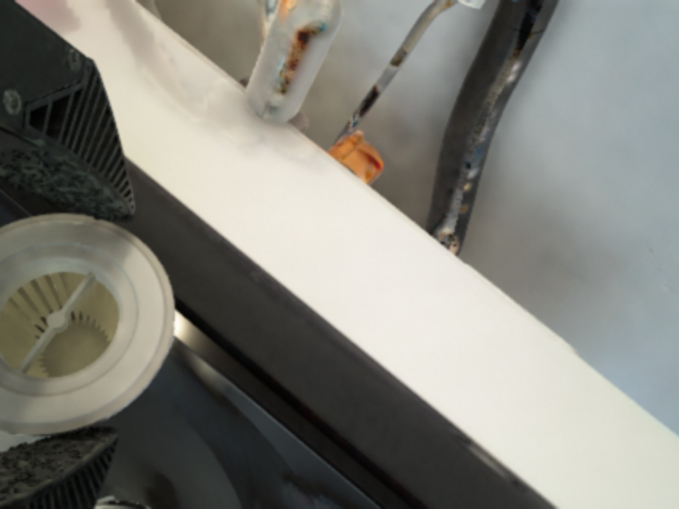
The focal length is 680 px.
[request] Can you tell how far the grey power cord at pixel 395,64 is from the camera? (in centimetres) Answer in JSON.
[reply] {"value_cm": 45.5}
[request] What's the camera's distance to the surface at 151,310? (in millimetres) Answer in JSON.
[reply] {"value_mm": 192}
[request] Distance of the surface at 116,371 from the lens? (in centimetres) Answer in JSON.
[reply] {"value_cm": 18.3}
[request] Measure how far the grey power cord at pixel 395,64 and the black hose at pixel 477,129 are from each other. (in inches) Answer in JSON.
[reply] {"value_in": 4.2}
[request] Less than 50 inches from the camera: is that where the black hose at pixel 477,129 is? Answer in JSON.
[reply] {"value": true}
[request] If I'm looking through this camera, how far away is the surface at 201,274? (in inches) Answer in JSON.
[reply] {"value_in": 14.0}
